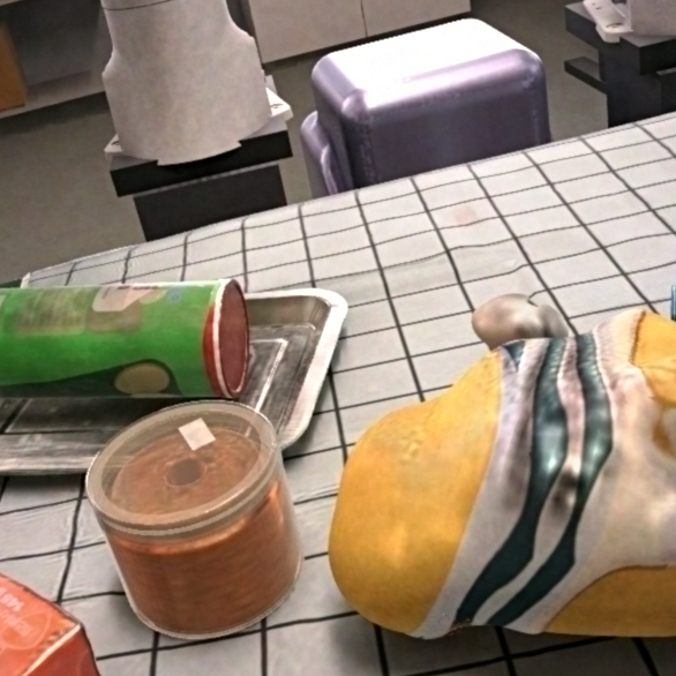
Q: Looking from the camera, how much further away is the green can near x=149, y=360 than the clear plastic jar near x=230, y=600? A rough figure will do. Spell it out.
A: thirteen centimetres
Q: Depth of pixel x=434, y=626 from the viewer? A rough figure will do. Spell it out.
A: thirty-five centimetres
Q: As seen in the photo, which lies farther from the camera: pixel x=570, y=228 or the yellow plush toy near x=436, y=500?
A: pixel x=570, y=228
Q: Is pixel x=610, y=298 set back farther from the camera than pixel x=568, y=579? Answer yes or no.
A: yes
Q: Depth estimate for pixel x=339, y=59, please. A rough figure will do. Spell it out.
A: one hundred five centimetres
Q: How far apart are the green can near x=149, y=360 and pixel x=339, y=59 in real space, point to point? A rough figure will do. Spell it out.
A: sixty-two centimetres
